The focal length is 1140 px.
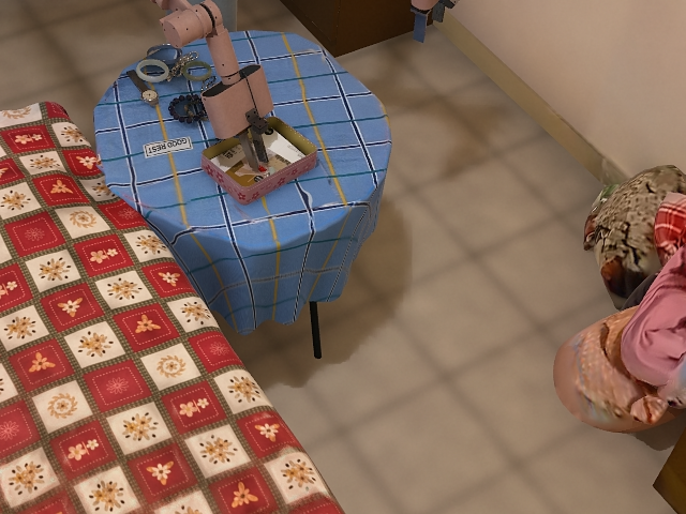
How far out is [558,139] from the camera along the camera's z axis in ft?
11.328

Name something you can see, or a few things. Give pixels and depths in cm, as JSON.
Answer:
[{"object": "dark purple bead bracelet", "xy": [173, 111], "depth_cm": 248.3}, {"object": "silver wristwatch", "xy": [148, 94], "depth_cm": 251.4}, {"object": "pink metal tin box", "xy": [303, 163], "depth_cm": 238.1}, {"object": "pale jade bangle", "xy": [165, 75], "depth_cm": 256.4}]

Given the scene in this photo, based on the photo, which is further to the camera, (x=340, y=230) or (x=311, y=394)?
(x=311, y=394)

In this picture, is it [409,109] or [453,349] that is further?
[409,109]

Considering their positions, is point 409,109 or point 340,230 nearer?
point 340,230

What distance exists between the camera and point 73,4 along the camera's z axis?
368.8 centimetres

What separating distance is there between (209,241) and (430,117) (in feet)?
4.456

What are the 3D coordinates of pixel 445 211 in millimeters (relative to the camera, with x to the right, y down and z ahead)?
(288, -128, 3225)

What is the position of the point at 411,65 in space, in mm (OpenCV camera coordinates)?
(216, -608, 3638)

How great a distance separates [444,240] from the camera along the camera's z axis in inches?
124.04

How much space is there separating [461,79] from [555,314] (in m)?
0.951

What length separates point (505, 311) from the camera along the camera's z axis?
3003 mm

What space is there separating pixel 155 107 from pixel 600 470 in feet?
4.369

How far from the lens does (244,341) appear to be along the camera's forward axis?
9.391 feet

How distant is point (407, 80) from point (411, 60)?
10.3 cm

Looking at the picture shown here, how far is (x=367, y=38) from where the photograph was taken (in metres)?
3.647

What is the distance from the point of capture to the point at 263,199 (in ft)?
7.726

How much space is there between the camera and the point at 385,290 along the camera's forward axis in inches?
118.59
